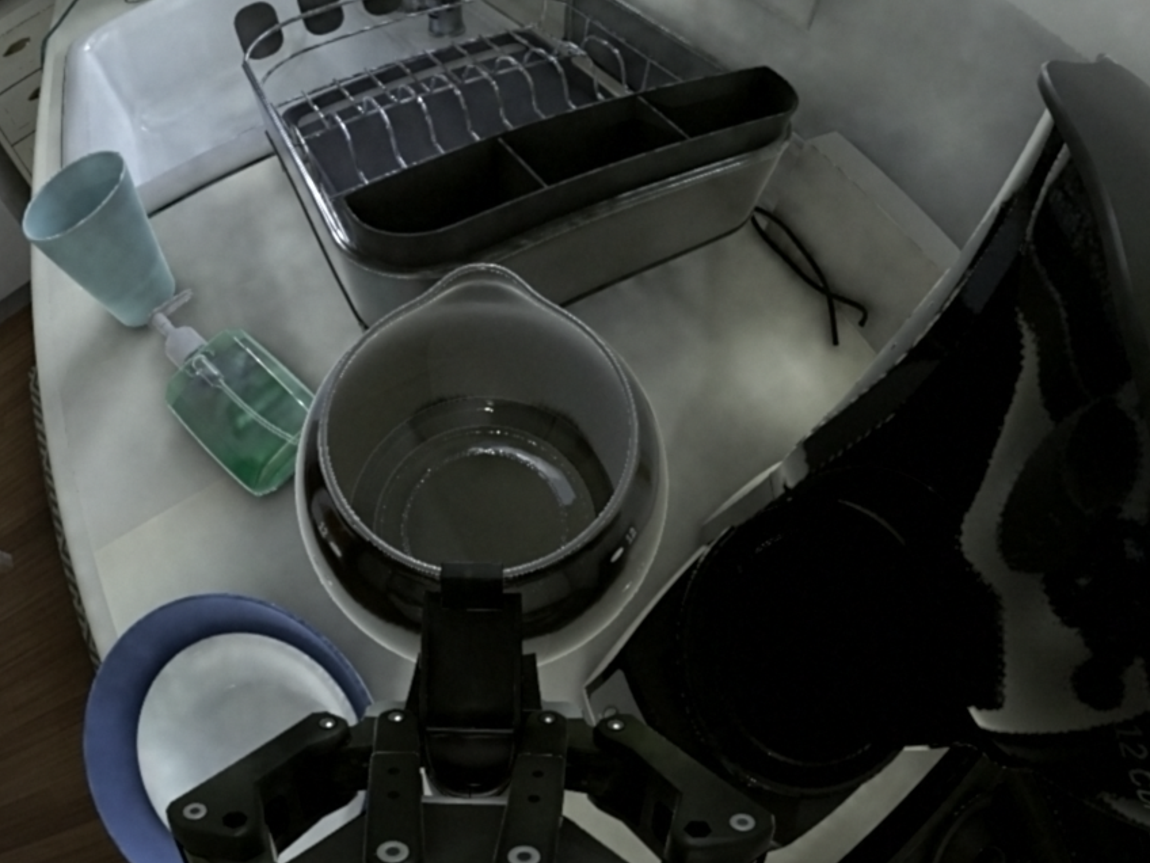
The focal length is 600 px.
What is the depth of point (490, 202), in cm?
31.9
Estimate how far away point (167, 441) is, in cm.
37.9
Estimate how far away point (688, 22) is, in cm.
44.0
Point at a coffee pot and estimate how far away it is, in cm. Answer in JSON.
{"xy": [518, 509], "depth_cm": 30.8}
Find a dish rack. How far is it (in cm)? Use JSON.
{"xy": [723, 198], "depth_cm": 33.4}
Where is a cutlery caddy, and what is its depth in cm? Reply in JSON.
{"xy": [553, 149], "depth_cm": 30.9}
